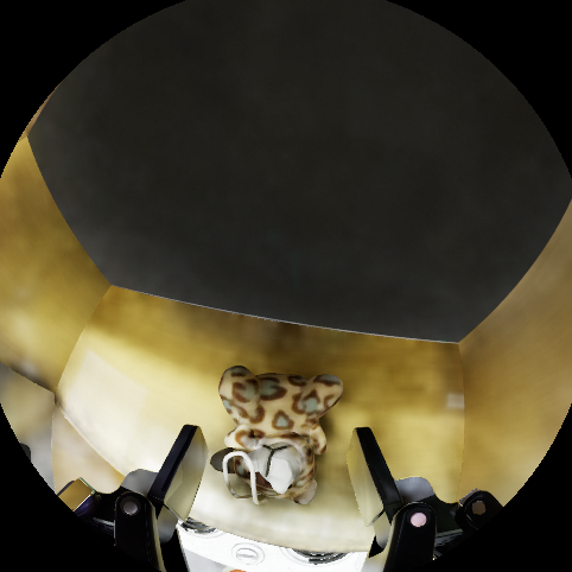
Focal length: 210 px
From the camera, how far is the surface at (223, 303)? Round it. Spell it out.
Five inches

Of the two, the surface at (386, 503) and the surface at (472, 415), which one is farther back?
The surface at (472, 415)

In this picture, how far from the camera is the surface at (189, 273)? Round it. Spell it out.
Five inches

Which is nearest the camera out of the surface at (207, 203) and the surface at (152, 256)?
The surface at (207, 203)

In this picture, how far from the camera is the surface at (328, 464)? Round it. Spell it out.
Three inches

What's the 3D distance the surface at (472, 415) to the surface at (207, 203)? Round it. Spell it out.
Seven inches

